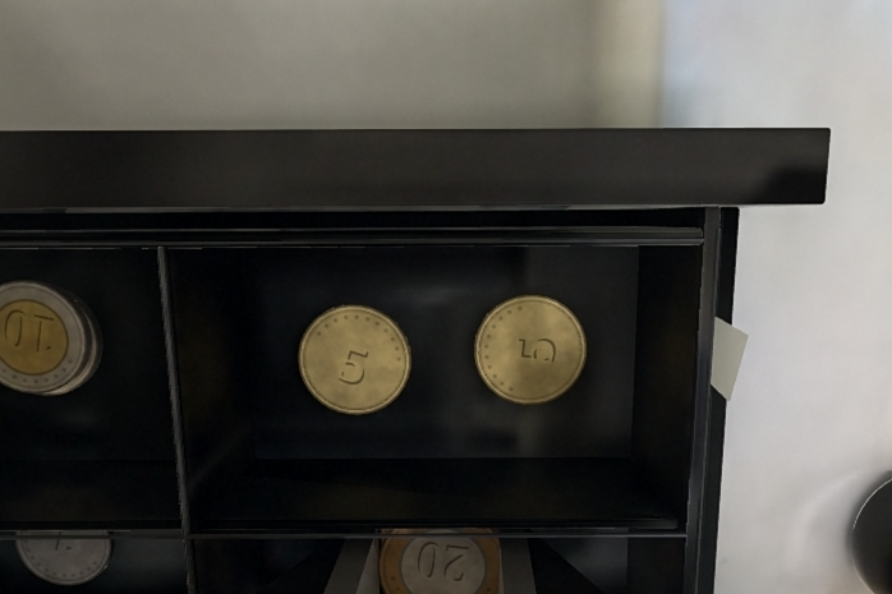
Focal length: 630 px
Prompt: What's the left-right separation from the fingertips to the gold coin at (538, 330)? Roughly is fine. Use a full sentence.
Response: Relative to the jaws, the side-to-side position of the gold coin at (538, 330) is 2 centimeters to the right.

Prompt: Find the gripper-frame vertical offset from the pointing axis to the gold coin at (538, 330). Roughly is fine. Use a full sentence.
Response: In the gripper's frame, the gold coin at (538, 330) sits relative to its pointing line, up or down, at 6 centimeters up.

